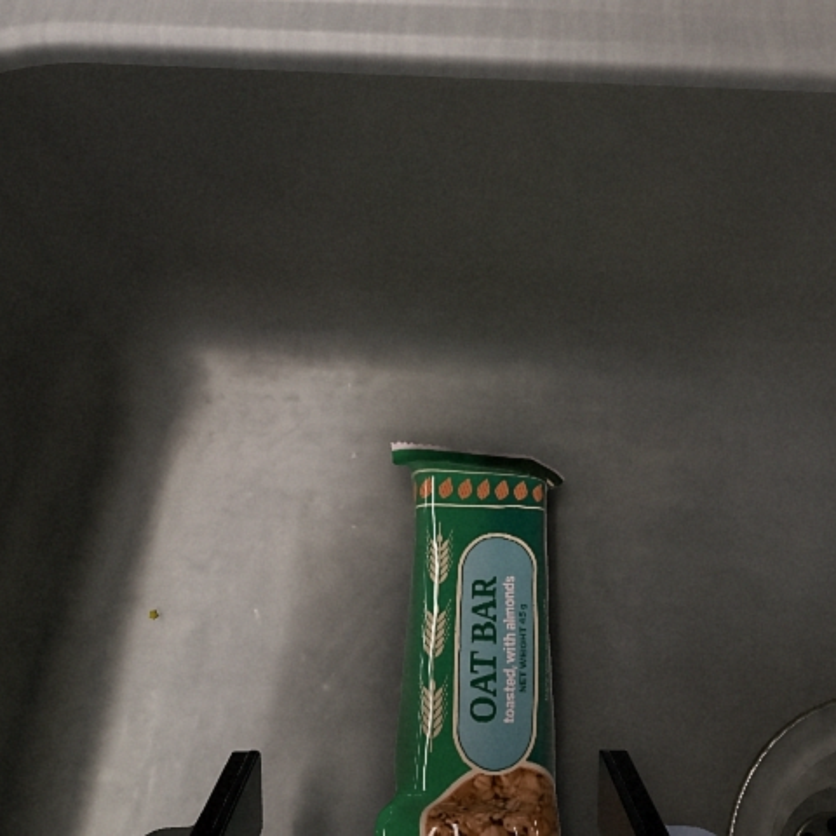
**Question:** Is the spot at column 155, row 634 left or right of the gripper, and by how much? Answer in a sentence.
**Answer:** I need to move sideways to line up with the spot at column 155, row 634, and the move is 8.7 centimetres to the left.

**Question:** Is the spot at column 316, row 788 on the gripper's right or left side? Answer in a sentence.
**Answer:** To line up with the spot at column 316, row 788, the gripper must shift left.

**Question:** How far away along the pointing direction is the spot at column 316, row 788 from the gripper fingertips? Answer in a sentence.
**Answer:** For the fingertips to be even with the spot at column 316, row 788, the arm must advance 1.6 centimetres.

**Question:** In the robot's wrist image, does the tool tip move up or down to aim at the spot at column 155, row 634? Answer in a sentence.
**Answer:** In the gripper's camera frame, the direction toward the spot at column 155, row 634 is up.

